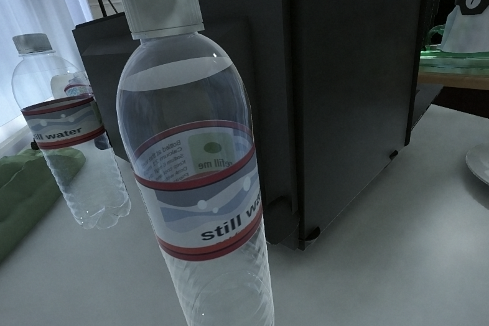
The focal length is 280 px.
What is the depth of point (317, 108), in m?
0.18
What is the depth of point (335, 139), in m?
0.21
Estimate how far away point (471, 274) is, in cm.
20.3
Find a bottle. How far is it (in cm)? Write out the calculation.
Location: (64, 114)
Opposite edges: (31, 51), (116, 222)
Apparent span = sqrt((116 - 31)**2 + (222 - 51)**2) = 191 px
Actual span ~ 17.4 cm
Distance = focal length * actual span / apparent span = 280 * 17.4 / 191 = 25.5 cm
